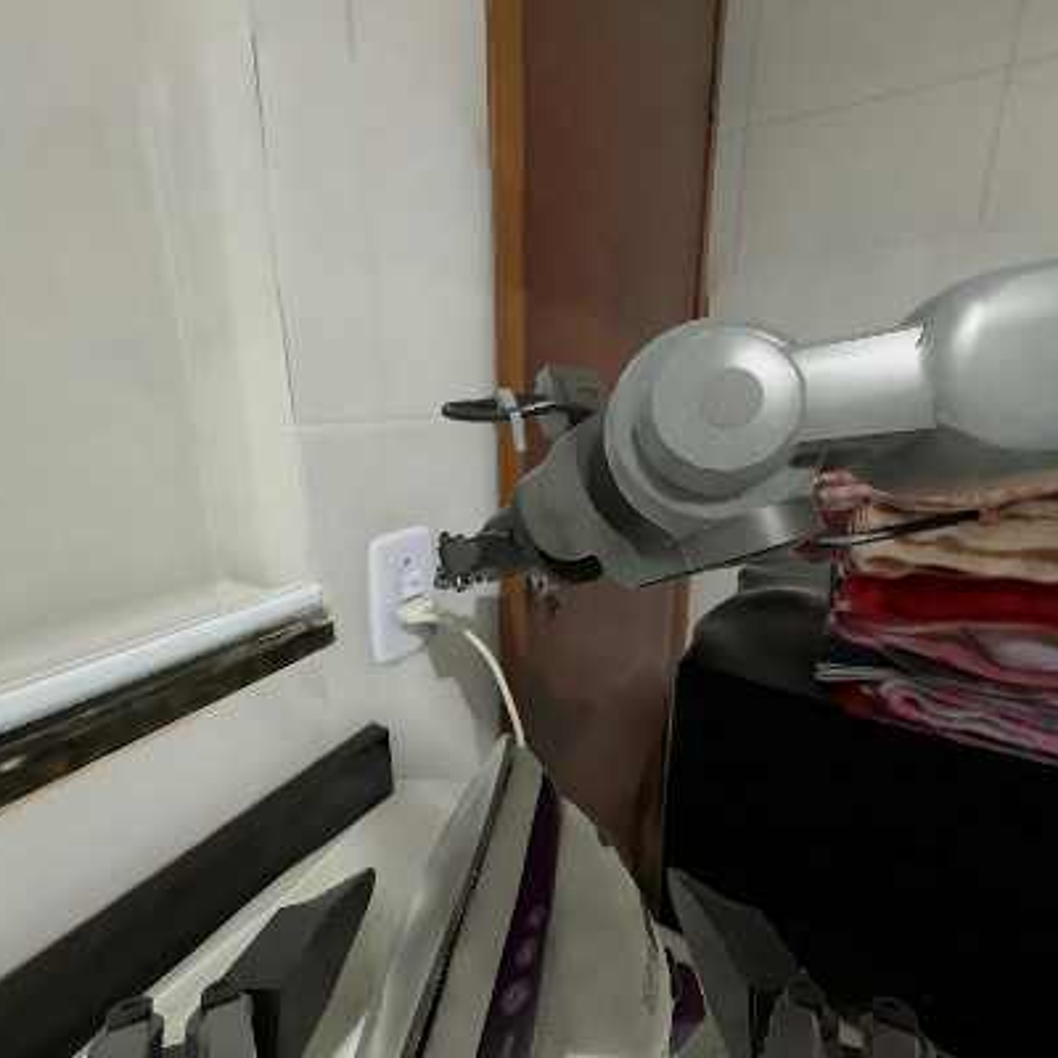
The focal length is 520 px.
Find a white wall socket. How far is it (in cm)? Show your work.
Location: (384, 644)
Opposite edges: (402, 529), (402, 655)
Apparent size = 655 − 529 = 126 px
True size ≈ 12.1 cm
Distance from the camera = focal length × true size ÷ apparent size = 520 × 12.1 ÷ 126 = 49.9 cm
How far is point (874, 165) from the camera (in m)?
1.065
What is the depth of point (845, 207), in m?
1.103
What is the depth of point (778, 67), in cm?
111.0
